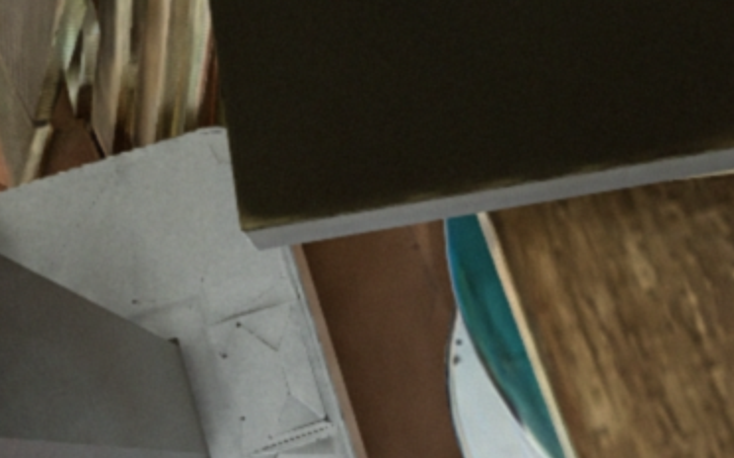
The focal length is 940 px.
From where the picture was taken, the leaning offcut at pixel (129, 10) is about 83.7 cm away.
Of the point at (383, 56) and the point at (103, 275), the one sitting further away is the point at (103, 275).
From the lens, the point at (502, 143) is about 18.5 cm away.
